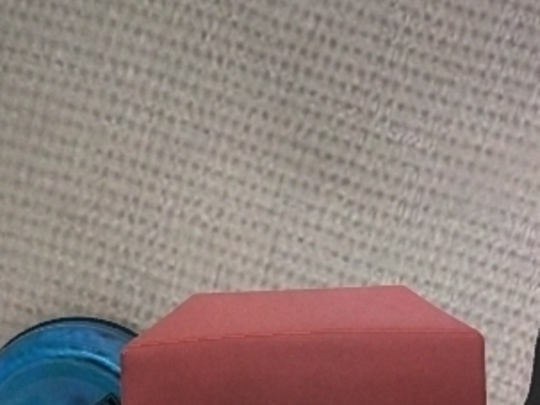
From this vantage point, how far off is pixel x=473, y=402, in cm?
10.0 centimeters, roughly.
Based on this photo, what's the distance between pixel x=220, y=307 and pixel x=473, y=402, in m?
They're about 0.066 meters apart.
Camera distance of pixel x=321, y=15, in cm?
Somewhere near 35.3 centimeters.
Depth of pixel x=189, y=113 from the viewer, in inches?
It's about 14.1 inches away.
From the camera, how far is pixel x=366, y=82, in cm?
Somewhere near 35.3 centimeters.
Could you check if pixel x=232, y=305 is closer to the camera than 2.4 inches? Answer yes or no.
no
